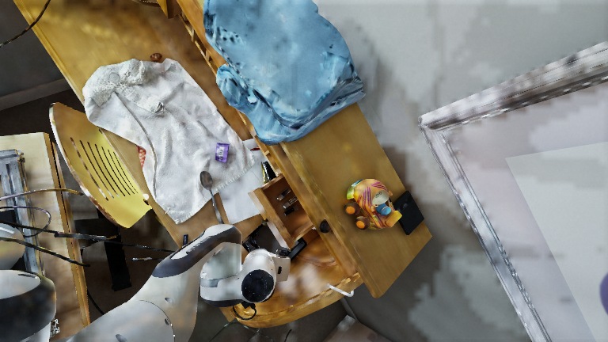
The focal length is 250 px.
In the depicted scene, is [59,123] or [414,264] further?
[414,264]

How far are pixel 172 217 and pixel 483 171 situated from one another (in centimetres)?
86.9

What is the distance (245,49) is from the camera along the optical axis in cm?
49.5

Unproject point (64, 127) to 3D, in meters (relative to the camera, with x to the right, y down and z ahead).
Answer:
(-0.698, -0.126, 0.730)

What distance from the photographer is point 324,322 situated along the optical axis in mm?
1782

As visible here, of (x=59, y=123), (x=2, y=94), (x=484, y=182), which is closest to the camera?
(x=484, y=182)

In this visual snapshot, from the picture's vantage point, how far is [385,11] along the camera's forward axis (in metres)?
0.531

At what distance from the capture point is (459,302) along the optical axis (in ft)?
2.710

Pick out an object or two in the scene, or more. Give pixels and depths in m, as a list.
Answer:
- toy (374, 196): 0.570 m
- blue cloth (273, 39): 0.502 m
- wooden drawer (274, 207): 0.796 m
- silver spoon (209, 181): 0.881 m
- white towel (153, 114): 0.841 m

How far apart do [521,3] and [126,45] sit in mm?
1053

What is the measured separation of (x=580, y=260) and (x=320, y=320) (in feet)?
5.346

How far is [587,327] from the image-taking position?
1.718 ft

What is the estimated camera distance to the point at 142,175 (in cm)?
80.8

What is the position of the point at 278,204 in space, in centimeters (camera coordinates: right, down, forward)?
(-8.2, 10.8, 80.3)

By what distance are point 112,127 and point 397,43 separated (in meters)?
0.851

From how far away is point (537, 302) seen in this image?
1.929 feet

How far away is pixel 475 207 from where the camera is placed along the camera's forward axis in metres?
0.578

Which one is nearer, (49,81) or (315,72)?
(315,72)
